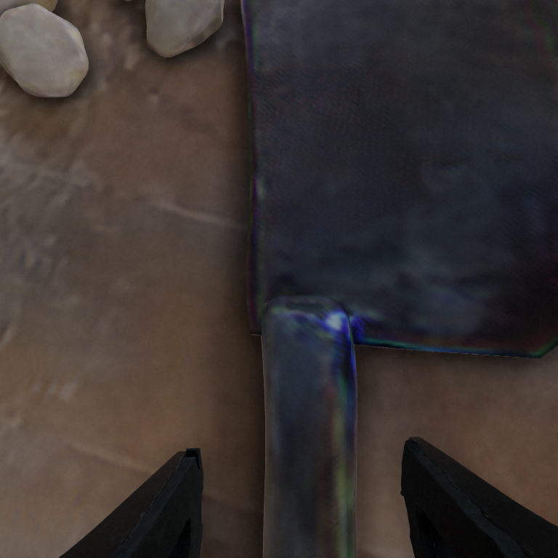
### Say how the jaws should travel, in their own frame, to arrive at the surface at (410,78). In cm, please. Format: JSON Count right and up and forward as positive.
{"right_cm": 4, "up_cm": 9, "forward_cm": 7}

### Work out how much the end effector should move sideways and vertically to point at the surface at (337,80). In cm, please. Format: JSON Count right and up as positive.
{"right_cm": 1, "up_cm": 9}

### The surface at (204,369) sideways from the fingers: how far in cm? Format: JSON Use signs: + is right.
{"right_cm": -3}

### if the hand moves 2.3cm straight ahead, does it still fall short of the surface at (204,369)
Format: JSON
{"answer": true}

